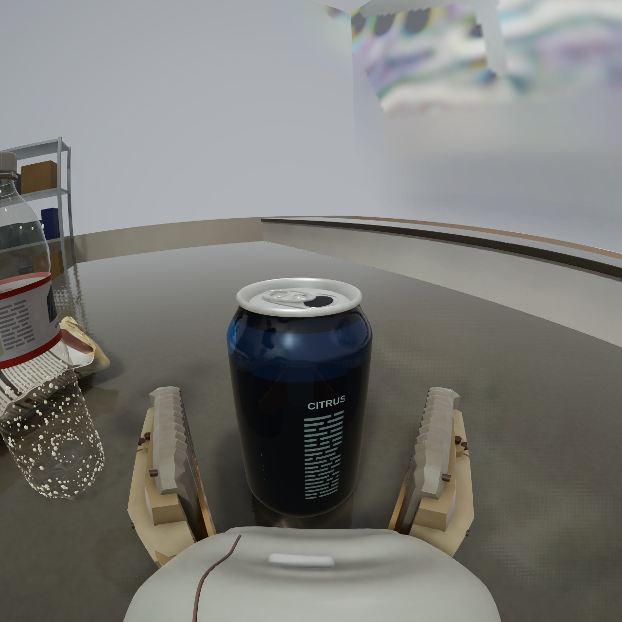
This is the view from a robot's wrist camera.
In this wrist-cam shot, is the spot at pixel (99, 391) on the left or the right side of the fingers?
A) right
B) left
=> B
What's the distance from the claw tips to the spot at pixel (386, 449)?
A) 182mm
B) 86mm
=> B
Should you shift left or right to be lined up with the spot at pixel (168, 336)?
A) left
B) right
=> A
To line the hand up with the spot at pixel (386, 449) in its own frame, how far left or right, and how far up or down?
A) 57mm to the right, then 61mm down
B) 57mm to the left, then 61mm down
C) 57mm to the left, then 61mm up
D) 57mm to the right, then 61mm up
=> A
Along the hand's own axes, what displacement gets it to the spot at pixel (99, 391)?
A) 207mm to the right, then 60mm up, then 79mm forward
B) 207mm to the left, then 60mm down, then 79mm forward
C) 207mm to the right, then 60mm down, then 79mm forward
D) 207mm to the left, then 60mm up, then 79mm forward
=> B
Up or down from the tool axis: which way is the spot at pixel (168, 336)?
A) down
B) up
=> A
